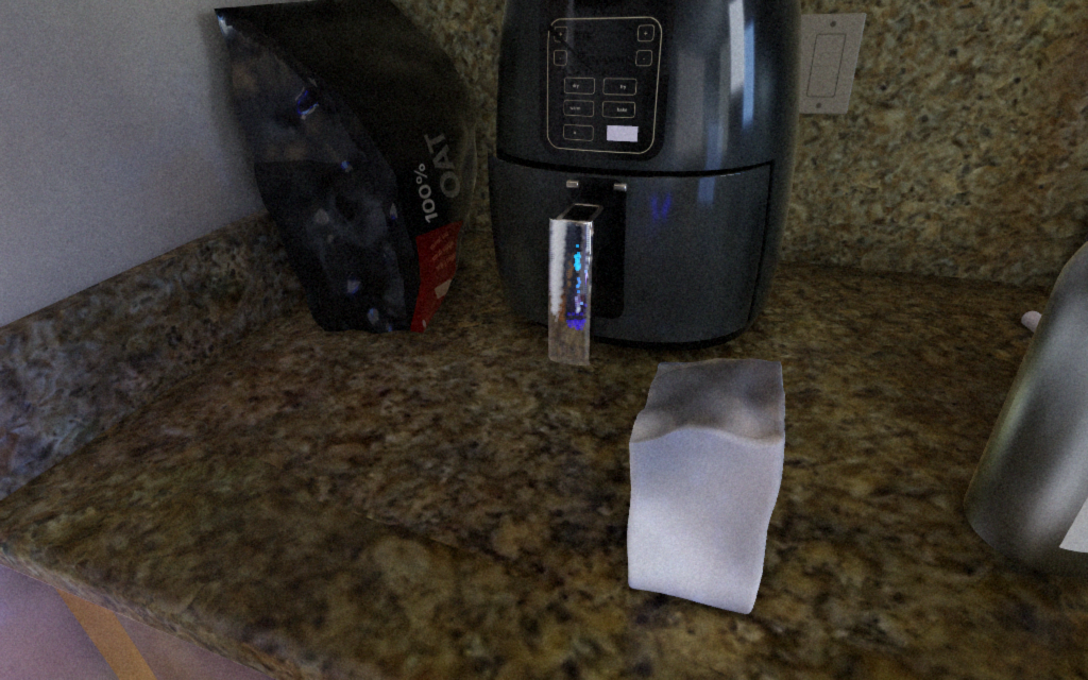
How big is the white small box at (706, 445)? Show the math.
True size ≈ 13.6 cm
Opposite edges: (692, 601), (714, 358)
Apparent size = √((714 − 692)² + (601 − 358)²) = 244 px
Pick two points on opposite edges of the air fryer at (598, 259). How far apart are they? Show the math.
True size ≈ 23.7 cm
Opposite edges: (495, 254), (757, 269)
Apparent size = √((757 − 495)² + (269 − 254)²) = 262 px
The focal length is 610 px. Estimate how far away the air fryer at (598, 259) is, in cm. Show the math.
Distance = focal length × true size / apparent size = 610 × 23.7 / 262 = 55.2 cm
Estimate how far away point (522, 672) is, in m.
0.316
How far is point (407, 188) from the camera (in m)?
0.571
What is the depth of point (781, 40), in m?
0.453
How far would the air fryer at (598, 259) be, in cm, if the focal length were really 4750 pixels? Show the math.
Distance = focal length × true size / apparent size = 4750 × 23.7 / 262 = 429.7 cm
